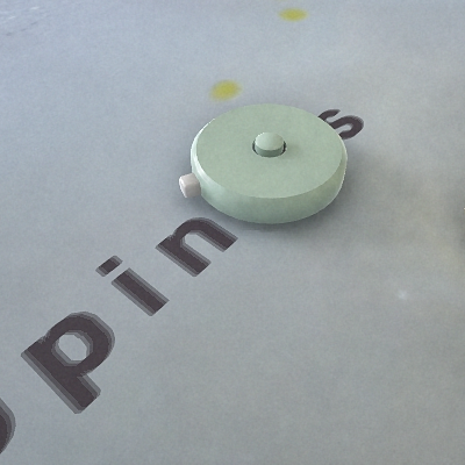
The real width of the green tape measure at (283, 180) is roughly 5 centimeters.
Looking through the camera, the green tape measure at (283, 180) is about 13 centimeters away.
